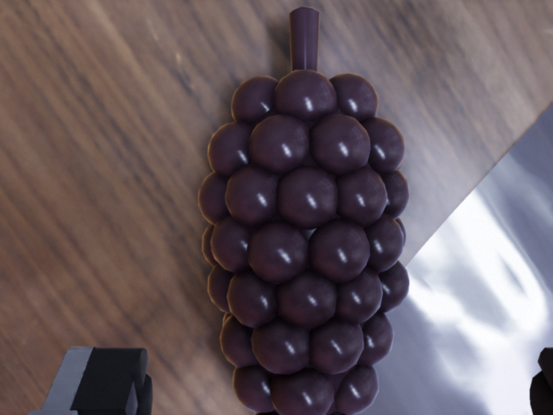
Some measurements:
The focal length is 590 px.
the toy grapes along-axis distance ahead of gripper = 0.038m.
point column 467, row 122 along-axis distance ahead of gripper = 0.107m.
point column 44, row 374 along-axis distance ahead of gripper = 0.068m.
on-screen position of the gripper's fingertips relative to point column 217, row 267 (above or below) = Below.
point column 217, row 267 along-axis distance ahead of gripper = 0.051m.
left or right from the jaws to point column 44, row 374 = Left.
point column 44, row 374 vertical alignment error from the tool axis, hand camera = Down 0.073m.
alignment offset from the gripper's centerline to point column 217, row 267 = Left 0.031m, down 0.012m.
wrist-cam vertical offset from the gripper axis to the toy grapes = Up 0.007m.
